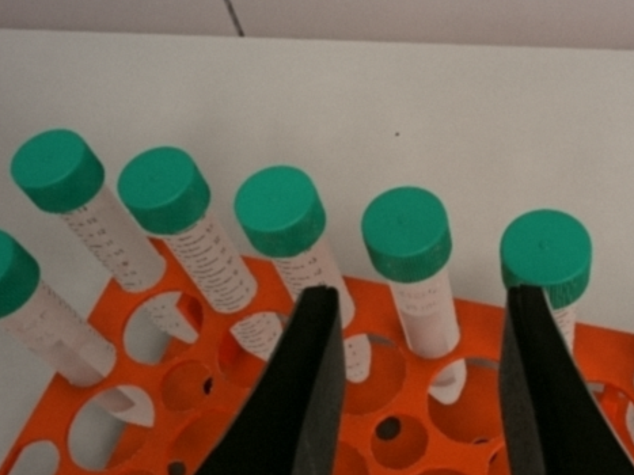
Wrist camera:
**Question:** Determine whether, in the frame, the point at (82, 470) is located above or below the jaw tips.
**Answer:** below

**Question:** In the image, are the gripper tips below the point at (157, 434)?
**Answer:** no

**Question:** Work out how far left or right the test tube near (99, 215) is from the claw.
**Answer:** 0.100 m left

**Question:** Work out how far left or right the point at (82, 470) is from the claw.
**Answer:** 0.105 m left

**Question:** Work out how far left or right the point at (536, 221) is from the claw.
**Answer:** 0.027 m right

